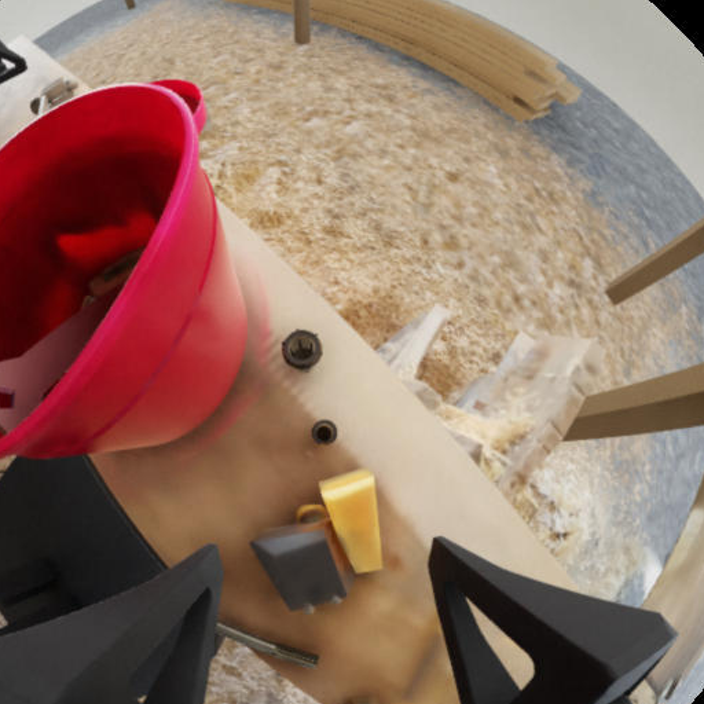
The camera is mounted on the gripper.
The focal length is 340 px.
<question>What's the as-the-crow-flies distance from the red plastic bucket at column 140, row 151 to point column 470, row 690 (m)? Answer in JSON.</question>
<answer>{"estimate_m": 0.199}</answer>
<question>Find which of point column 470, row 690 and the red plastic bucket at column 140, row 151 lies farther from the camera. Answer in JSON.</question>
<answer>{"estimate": "red plastic bucket at column 140, row 151"}</answer>
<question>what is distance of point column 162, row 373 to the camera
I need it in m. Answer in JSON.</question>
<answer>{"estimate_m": 0.069}</answer>
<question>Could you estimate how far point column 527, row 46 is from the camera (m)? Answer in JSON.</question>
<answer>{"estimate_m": 0.978}</answer>
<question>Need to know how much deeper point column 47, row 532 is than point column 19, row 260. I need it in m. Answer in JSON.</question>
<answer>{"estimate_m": 0.343}</answer>
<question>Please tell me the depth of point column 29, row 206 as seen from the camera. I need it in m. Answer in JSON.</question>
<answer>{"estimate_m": 0.084}</answer>
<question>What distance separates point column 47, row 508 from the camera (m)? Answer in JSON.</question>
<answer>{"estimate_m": 0.451}</answer>
